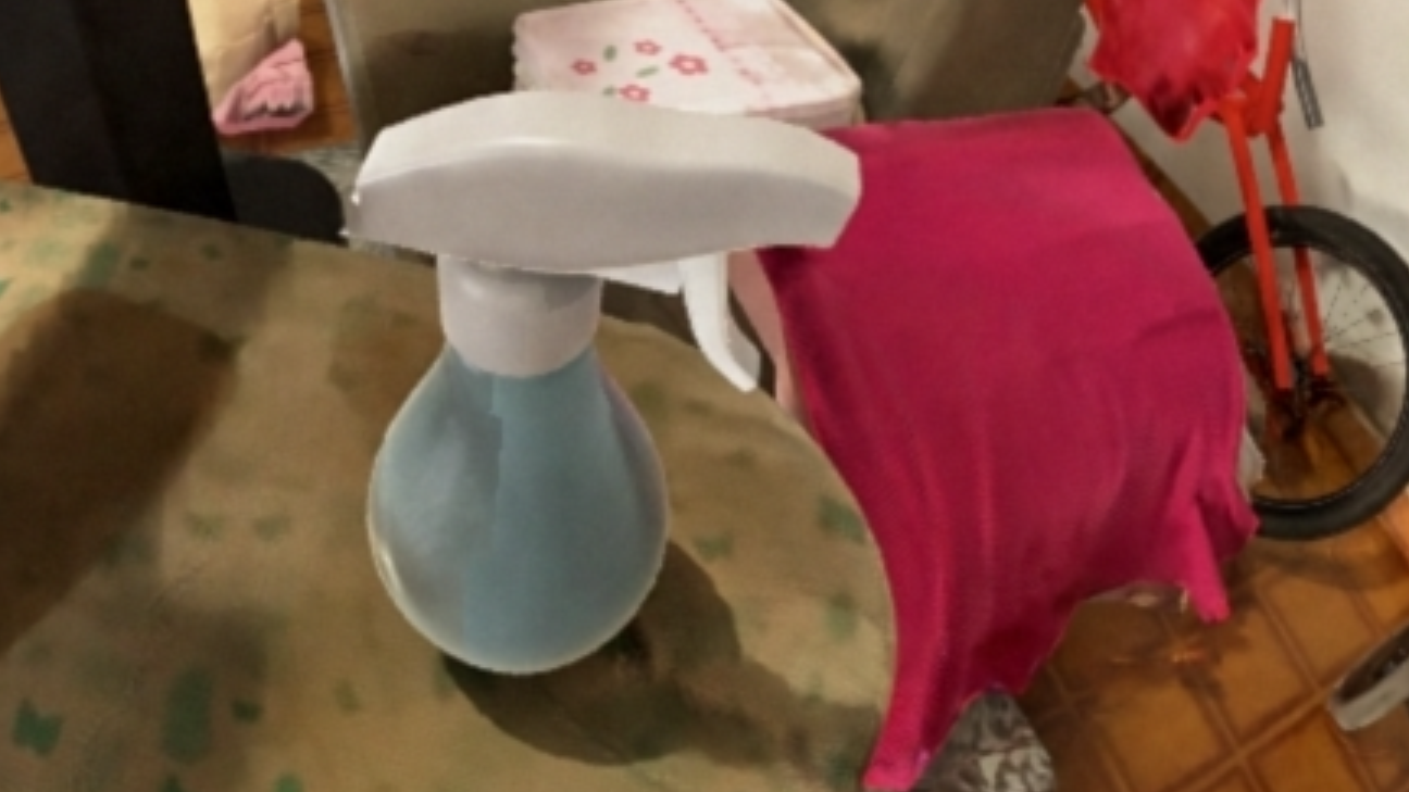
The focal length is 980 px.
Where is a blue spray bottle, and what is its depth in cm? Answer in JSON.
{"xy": [536, 575], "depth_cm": 21.9}
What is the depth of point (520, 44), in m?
1.030
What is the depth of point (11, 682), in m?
0.253
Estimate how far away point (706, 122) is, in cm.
16.0
